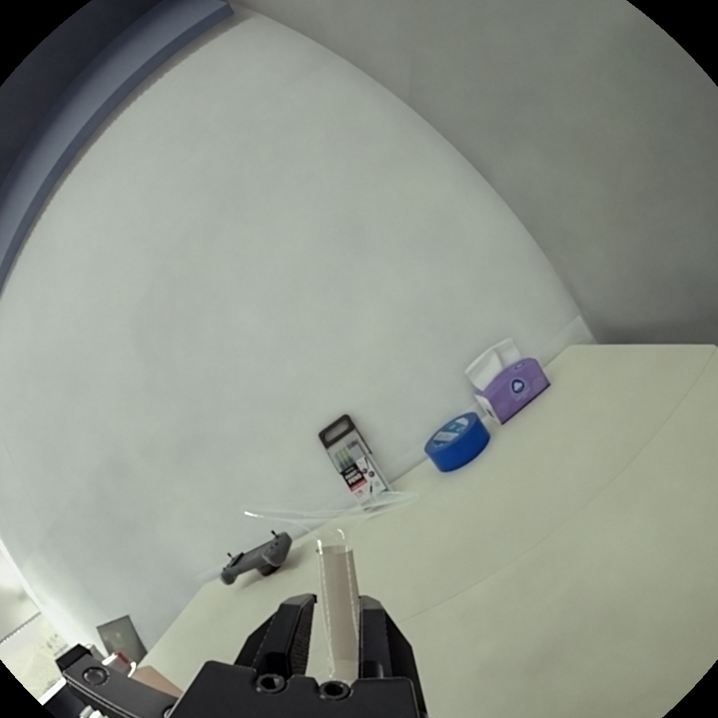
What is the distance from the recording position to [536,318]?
0.615 meters

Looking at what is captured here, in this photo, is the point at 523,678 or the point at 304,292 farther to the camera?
the point at 304,292

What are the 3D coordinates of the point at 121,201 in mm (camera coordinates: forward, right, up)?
(710, -742, 504)

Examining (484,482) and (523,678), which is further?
(484,482)

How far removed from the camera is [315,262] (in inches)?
25.86

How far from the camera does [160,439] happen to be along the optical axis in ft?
2.329

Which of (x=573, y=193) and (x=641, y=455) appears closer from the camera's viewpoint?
(x=641, y=455)

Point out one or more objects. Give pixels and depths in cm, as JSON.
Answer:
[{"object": "blue tape roll", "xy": [462, 438], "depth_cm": 49.2}, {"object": "dark gray game controller", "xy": [244, 562], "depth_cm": 53.4}, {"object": "purple tissue pack", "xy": [504, 387], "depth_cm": 53.3}, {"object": "marker pen case", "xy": [363, 473], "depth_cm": 58.2}, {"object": "clear wine glass", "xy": [342, 581], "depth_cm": 9.6}]

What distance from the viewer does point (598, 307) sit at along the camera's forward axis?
528 mm

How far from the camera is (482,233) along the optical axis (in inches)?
24.45

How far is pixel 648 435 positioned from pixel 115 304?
114.2cm

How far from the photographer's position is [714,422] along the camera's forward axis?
0.153 m

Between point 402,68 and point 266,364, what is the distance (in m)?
0.762

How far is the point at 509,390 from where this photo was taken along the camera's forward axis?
0.530 m

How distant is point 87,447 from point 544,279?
55.25 inches

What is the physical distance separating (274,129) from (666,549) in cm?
101.5

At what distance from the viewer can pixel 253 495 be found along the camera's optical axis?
0.688 m

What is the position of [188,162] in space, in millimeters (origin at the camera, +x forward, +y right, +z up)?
(683, -479, 561)
